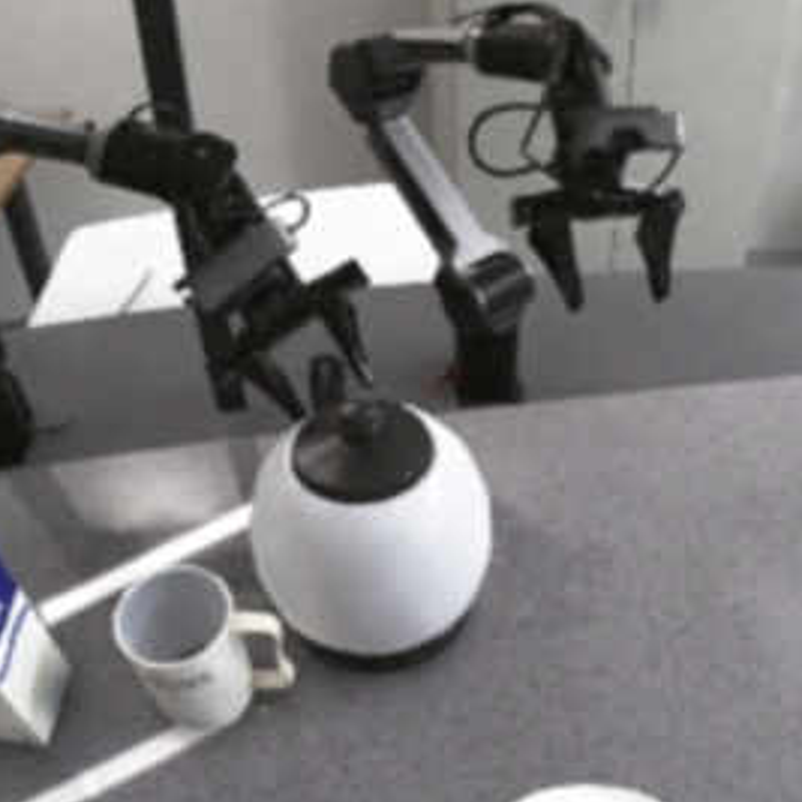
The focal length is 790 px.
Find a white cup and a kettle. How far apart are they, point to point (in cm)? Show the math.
White cup: pixel (196, 689), depth ~ 48.4 cm
Kettle: pixel (410, 593), depth ~ 48.6 cm
Gap in the image plane ~ 15.3 cm
Depth gap = 48.6 - 48.4 = 0.2 cm
Total distance = sqrt(gap in the image plane**2 + depth gap**2) = sqrt(15.3**2 + 0.2**2) = 15.3 cm
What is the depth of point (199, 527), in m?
0.67
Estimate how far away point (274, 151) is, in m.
2.28
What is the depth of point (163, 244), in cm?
124.2
